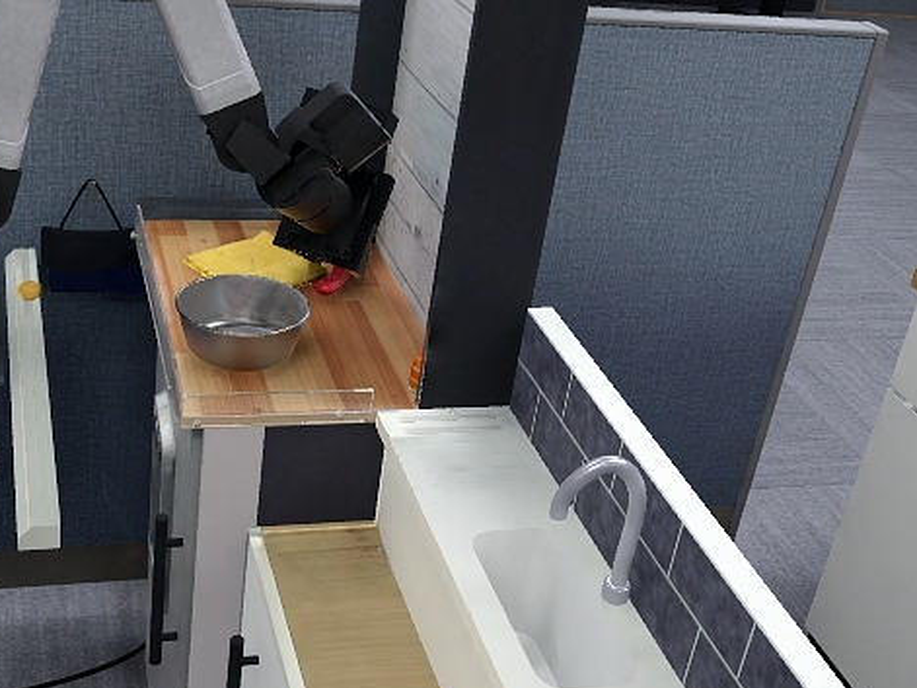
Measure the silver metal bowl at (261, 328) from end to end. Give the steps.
Actual span ≈ 10.7 cm
Edges: (181, 323), (303, 323)
Span in pixels = 303 − 181 = 122 px
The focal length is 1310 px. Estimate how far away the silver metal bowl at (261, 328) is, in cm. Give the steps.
Distance = focal length × actual span ÷ span in pixels = 1310 × 10.7 ÷ 122 = 114.9 cm
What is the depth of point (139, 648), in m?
1.685
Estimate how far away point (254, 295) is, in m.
1.223
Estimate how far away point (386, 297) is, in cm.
131.7
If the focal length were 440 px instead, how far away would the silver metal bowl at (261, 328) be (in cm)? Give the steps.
Distance = focal length × actual span ÷ span in pixels = 440 × 10.7 ÷ 122 = 38.6 cm
